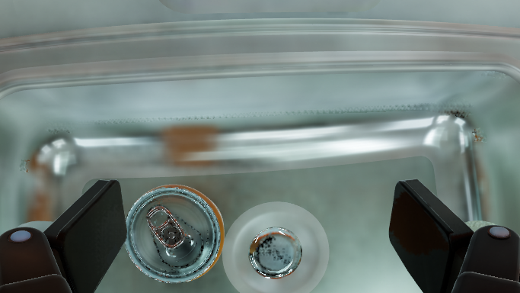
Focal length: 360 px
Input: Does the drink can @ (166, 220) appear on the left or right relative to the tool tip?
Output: left
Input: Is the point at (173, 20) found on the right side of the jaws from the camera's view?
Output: no
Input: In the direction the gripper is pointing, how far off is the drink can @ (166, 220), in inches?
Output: approx. 2.3 in
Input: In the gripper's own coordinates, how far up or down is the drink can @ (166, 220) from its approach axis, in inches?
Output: down: 1.7 in
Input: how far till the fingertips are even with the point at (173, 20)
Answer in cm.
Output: approx. 10.1 cm
